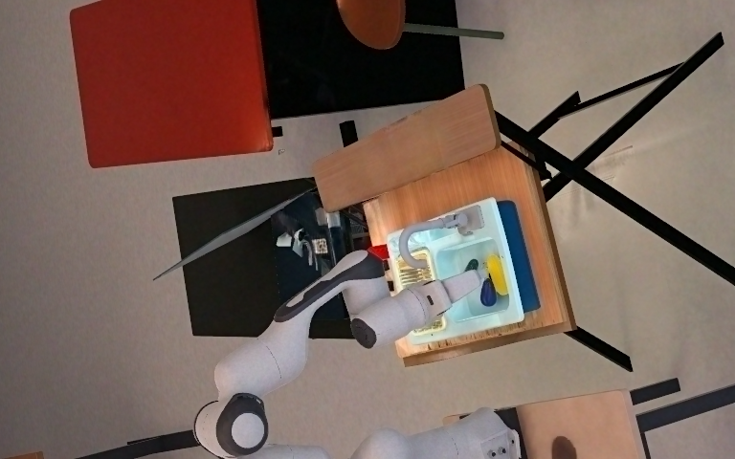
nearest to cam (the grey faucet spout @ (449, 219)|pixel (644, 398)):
grey faucet spout @ (449, 219)
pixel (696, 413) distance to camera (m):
2.99
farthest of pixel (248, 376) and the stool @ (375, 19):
stool @ (375, 19)
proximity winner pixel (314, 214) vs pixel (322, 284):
pixel (322, 284)
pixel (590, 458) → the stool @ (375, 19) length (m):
1.40
